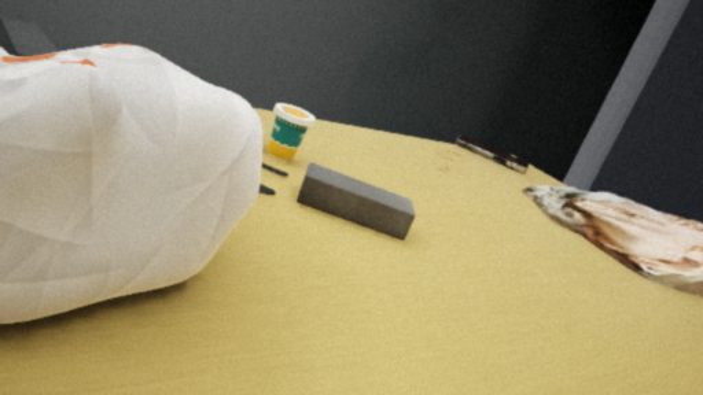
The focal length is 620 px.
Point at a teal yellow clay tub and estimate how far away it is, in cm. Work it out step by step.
Pixel: (286, 141)
Edge pixels: (278, 157), (291, 123)
Size in the image = √((291 - 278)² + (157 - 123)²) = 36 px
Real size ≈ 4.6 cm
Distance from the camera = focal length · real size / size in the image = 620 · 4.6 / 36 = 79.2 cm
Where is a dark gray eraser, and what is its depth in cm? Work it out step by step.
Pixel: (330, 183)
Edge pixels: (302, 181), (411, 222)
Size in the image = √((411 - 302)² + (222 - 181)²) = 116 px
Real size ≈ 12.1 cm
Distance from the camera = focal length · real size / size in the image = 620 · 12.1 / 116 = 64.7 cm
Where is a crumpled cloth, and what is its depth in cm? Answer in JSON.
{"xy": [551, 199], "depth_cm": 105.6}
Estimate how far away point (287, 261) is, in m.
0.514
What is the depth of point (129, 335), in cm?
35.7
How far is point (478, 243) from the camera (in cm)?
73.6
